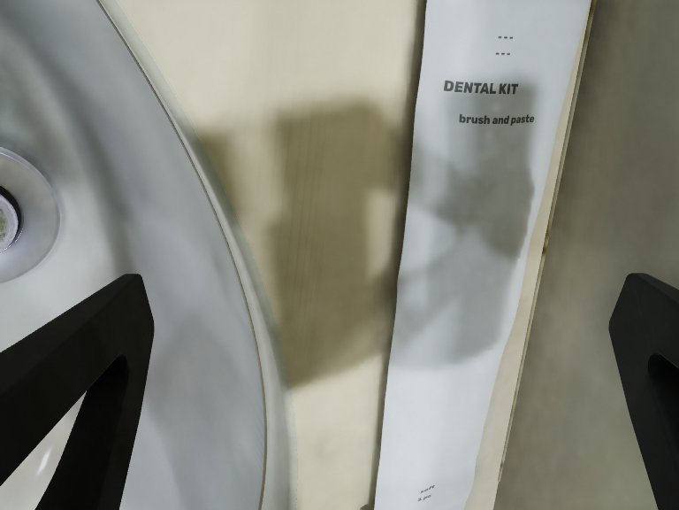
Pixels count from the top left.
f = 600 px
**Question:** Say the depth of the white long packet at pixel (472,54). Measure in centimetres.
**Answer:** Roughly 11.2 centimetres from the viewpoint.

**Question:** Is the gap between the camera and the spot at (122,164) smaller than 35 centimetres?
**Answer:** Yes.

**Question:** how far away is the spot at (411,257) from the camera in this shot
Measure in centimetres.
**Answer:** Close to 13.5 centimetres.

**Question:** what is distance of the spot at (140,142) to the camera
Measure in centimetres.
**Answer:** Roughly 20.0 centimetres.

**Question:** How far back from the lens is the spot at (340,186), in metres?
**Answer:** The depth is 0.124 metres.

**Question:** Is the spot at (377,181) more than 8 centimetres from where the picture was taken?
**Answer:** Yes.

